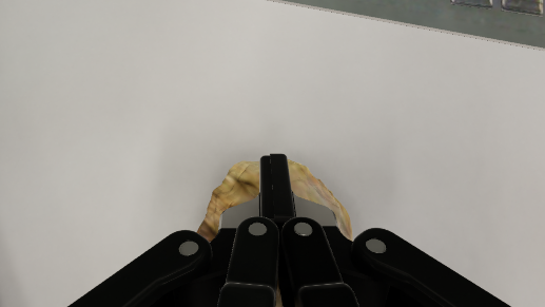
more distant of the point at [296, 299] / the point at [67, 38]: The point at [67, 38]
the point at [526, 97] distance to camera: 0.226 m
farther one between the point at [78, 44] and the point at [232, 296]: The point at [78, 44]
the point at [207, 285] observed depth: 0.098 m
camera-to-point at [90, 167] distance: 0.203 m
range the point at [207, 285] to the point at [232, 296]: 0.021 m
